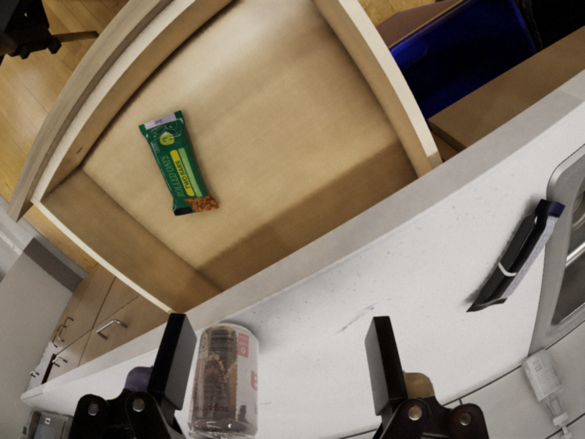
Which one's further back, the soap pump bottle seen at [552, 392] or the cabinet door seen at [88, 315]? -> The cabinet door
Which one's further back, the point at [135, 366] or the point at [479, 177]? -> The point at [135, 366]
Which one's further back, the green snack bar seen at [182, 186] or the black snack bar seen at [533, 239]? -> The green snack bar
Which one's further back, the drink can seen at [215, 414] or the point at [367, 177]? -> The point at [367, 177]
Which one's further back, the point at [272, 206] or the point at [293, 128]? -> The point at [272, 206]
For this image, determine the depth of the point at [411, 289]. -> 24 cm
What's the range from the camera to the point at [258, 336]? -> 27 cm
